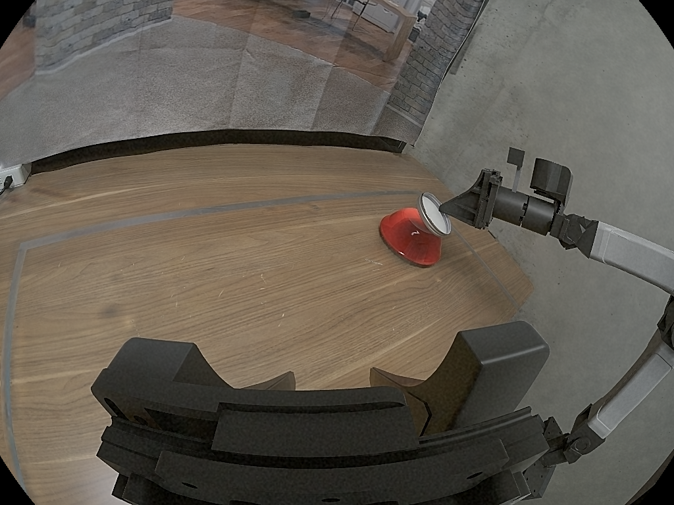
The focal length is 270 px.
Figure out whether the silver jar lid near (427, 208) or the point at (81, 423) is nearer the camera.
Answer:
point at (81, 423)
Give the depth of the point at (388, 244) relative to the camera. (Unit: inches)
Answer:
22.4
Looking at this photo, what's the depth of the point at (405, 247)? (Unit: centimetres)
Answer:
55.4
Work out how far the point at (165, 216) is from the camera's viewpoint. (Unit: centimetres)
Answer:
41.6
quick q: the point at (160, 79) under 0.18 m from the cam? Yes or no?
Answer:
No
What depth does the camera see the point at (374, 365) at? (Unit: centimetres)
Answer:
38.0
